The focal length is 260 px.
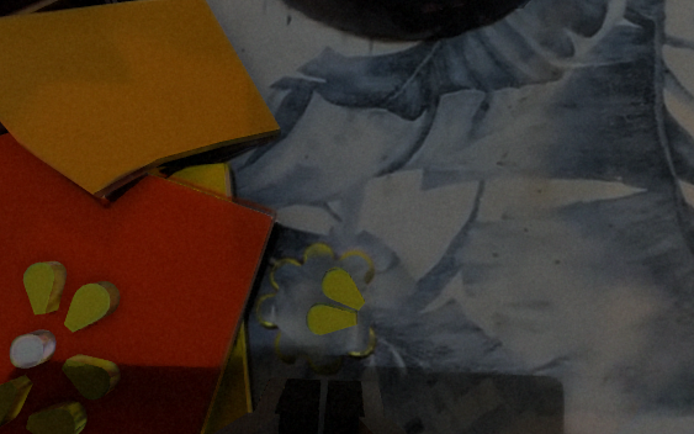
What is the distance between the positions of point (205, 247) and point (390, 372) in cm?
9.1

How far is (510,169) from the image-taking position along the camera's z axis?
0.371 feet

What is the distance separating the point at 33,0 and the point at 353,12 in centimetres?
12.4

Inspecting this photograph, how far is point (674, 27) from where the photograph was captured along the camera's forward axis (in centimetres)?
11.6

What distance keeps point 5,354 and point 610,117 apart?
26.4 centimetres

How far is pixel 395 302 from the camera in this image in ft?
0.36

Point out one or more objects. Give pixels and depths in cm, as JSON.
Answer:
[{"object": "white disc", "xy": [26, 353], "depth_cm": 9.3}]

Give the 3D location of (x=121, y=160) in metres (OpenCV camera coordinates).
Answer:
(-0.082, -0.020, 0.094)

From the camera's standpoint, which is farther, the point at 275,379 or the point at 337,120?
the point at 337,120

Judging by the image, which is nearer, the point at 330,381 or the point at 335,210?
the point at 330,381

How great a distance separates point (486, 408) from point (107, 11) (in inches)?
8.85

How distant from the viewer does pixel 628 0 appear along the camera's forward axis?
0.383ft

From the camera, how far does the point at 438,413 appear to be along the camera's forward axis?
108 mm

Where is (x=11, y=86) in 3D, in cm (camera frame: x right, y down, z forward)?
(-11.7, -4.6, 9.0)

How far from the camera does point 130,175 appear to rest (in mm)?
95

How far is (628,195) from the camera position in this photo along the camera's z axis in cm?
11.2

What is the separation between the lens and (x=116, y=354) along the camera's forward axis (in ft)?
0.32
